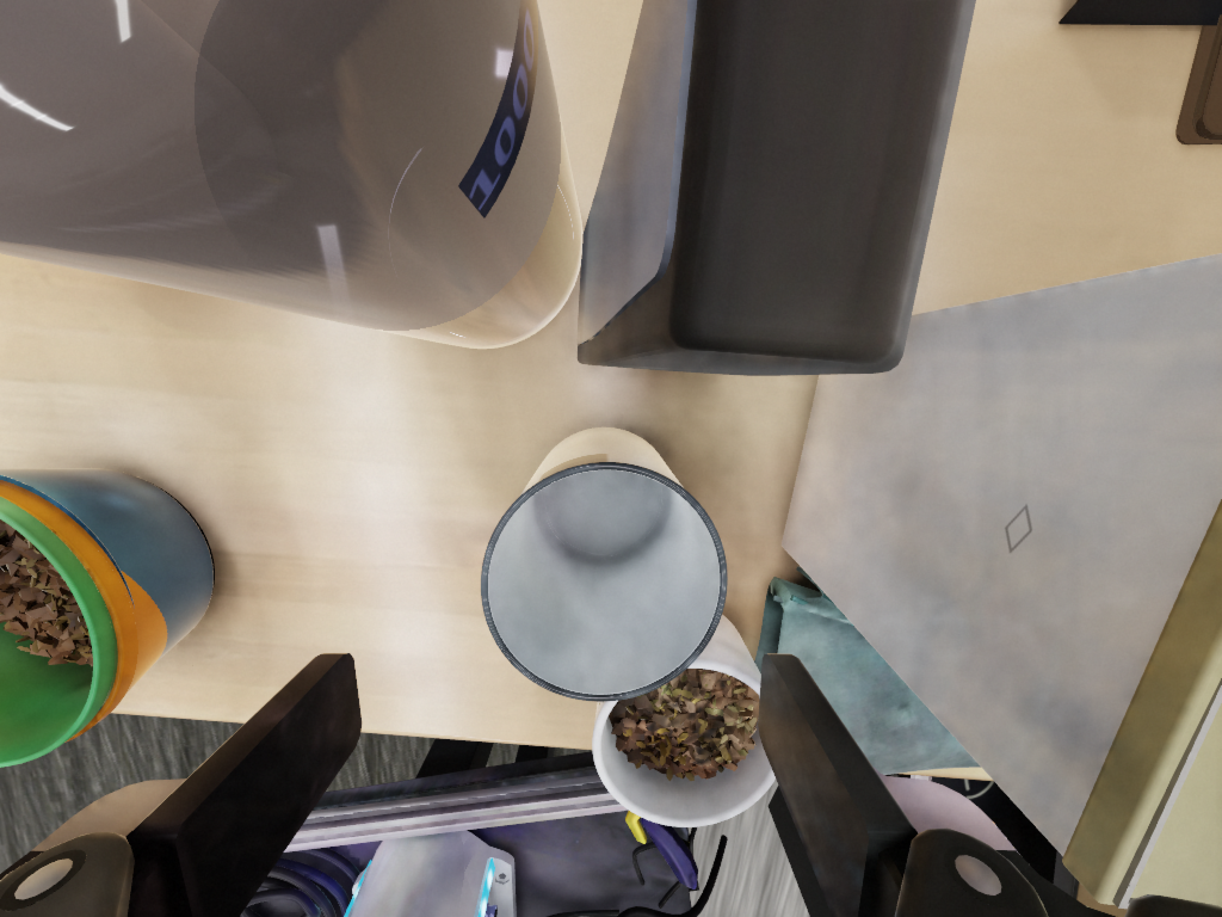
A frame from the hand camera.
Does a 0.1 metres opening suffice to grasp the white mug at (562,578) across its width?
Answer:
Yes
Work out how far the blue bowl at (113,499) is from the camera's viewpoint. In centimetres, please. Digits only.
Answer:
19.0
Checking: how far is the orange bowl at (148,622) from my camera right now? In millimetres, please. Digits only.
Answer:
185
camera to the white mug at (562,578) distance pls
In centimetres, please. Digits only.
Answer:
19.5
